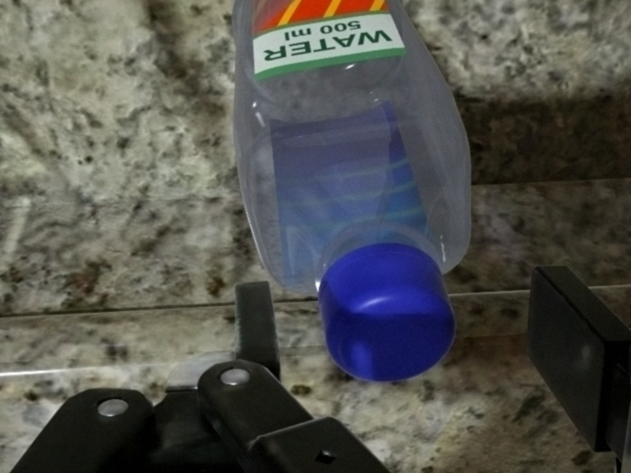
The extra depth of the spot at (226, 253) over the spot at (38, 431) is 2.0 in.
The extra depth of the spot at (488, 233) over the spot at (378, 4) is 3.7 in.
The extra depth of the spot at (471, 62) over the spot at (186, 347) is 2.3 in.
